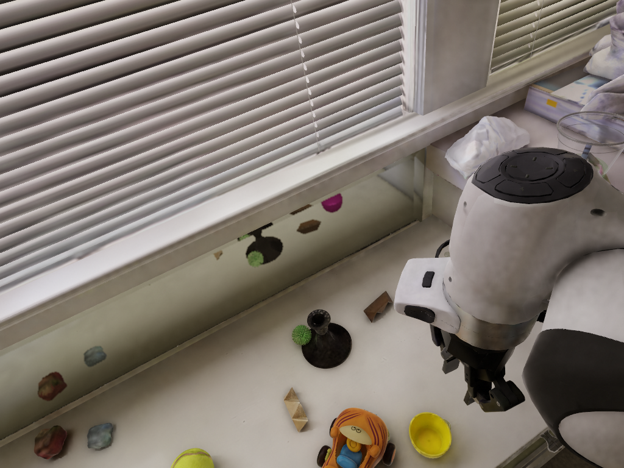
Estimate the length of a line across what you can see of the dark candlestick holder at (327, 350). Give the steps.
Actual size ≈ 9.1 cm
Opposite edges: (322, 368), (331, 322)
Apparent size = √((331 − 322)² + (368 − 322)²) = 47 px
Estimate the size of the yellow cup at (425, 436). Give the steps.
Actual size ≈ 5.9 cm
Opposite edges: (413, 447), (445, 422)
Apparent size = √((445 − 413)² + (447 − 422)²) = 41 px
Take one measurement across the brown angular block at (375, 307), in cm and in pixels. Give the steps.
Actual size ≈ 6.1 cm
Opposite edges: (367, 316), (389, 296)
Apparent size = √((389 − 367)² + (316 − 296)²) = 30 px
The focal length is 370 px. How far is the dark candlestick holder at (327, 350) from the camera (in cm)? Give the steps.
Depth = focal length × actual size ÷ apparent size = 370 × 9.1 ÷ 47 = 71.6 cm
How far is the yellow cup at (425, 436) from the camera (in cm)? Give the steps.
Depth = focal length × actual size ÷ apparent size = 370 × 5.9 ÷ 41 = 53.2 cm
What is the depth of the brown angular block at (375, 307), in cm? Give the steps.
Depth = focal length × actual size ÷ apparent size = 370 × 6.1 ÷ 30 = 75.2 cm
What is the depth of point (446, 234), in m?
0.843
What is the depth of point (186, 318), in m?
0.701
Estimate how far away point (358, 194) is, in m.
0.736
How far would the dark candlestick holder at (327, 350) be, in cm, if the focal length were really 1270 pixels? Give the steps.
Depth = focal length × actual size ÷ apparent size = 1270 × 9.1 ÷ 47 = 245.9 cm
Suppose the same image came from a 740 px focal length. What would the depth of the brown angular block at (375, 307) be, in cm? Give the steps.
Depth = focal length × actual size ÷ apparent size = 740 × 6.1 ÷ 30 = 150.5 cm
